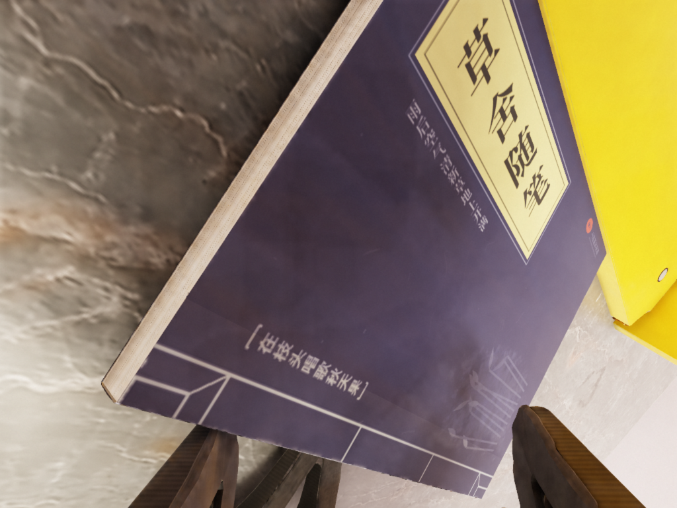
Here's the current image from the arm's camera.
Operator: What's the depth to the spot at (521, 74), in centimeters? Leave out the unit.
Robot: 13
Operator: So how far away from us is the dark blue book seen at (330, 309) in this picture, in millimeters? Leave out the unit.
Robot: 102
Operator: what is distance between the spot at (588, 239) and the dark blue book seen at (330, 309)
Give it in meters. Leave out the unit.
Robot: 0.15
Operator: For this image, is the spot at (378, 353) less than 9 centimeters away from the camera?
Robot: No.
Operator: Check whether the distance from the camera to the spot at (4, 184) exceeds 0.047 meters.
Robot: Yes.
